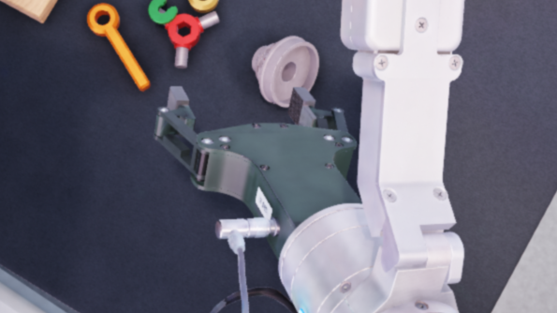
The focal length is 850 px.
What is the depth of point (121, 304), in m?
0.669
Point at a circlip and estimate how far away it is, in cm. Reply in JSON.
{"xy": [153, 9], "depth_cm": 68.7}
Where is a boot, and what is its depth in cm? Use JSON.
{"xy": [276, 60], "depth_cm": 64.3}
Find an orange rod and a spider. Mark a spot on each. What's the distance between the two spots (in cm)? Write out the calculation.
Orange rod: pixel (110, 27), depth ~ 69.0 cm
Spider: pixel (171, 27), depth ~ 68.7 cm
Offset in the image plane ~ 5.0 cm
Depth offset = 69.0 - 68.7 = 0.3 cm
Total distance = sqrt(offset in the image plane**2 + depth offset**2) = sqrt(5.0**2 + 0.3**2) = 5.0 cm
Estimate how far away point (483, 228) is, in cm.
67.2
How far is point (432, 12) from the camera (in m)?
0.317
